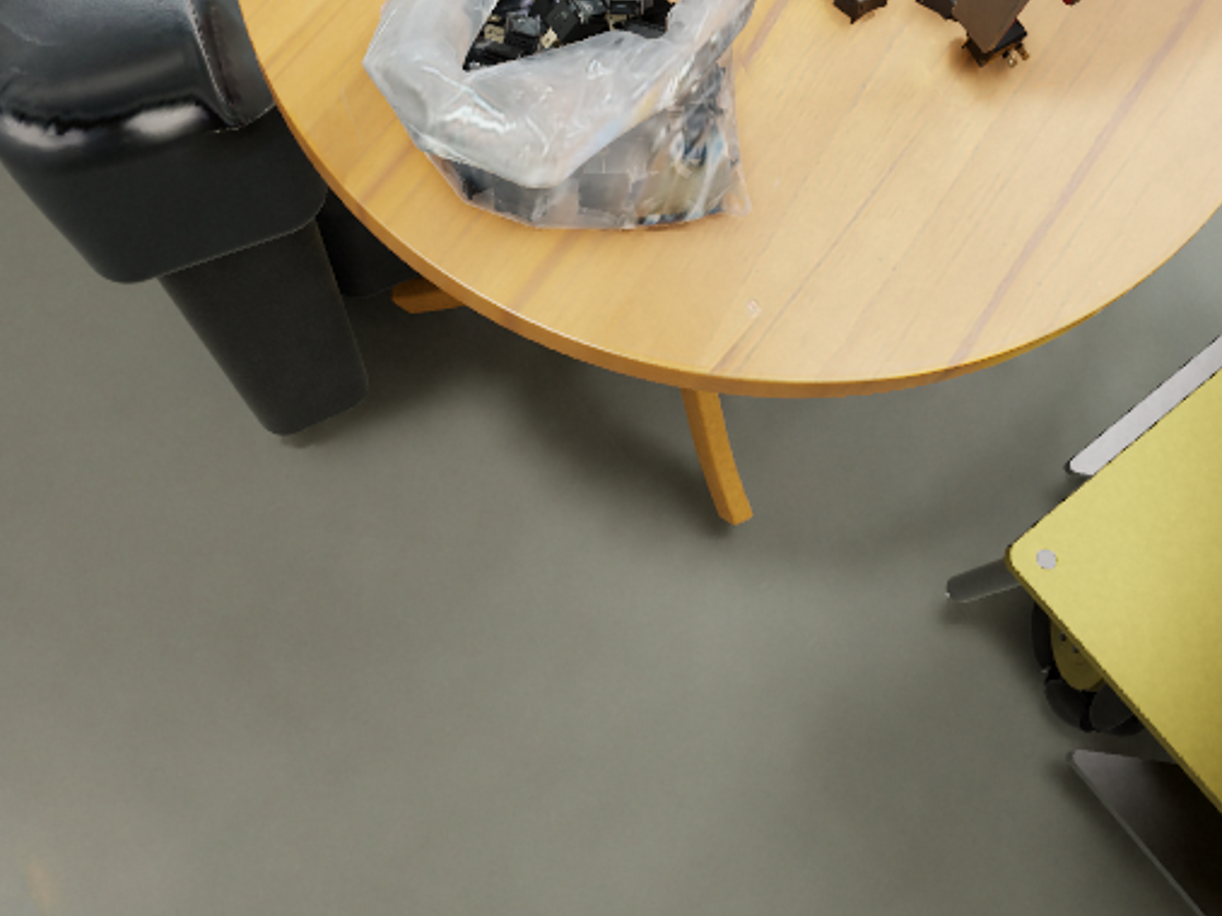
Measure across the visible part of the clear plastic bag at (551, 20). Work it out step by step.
Real size ≈ 13.2 cm
Edge pixels: (381, 5), (737, 38)
Size in the image = √((737 - 381)² + (38 - 5)²) = 358 px
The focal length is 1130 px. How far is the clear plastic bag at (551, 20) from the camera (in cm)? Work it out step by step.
Depth = focal length · real size / size in the image = 1130 · 13.2 / 358 = 41.7 cm
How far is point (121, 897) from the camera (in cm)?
88.8
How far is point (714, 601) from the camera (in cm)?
97.0
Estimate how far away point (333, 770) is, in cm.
92.1
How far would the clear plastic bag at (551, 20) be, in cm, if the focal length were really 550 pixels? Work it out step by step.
Depth = focal length · real size / size in the image = 550 · 13.2 / 358 = 20.3 cm
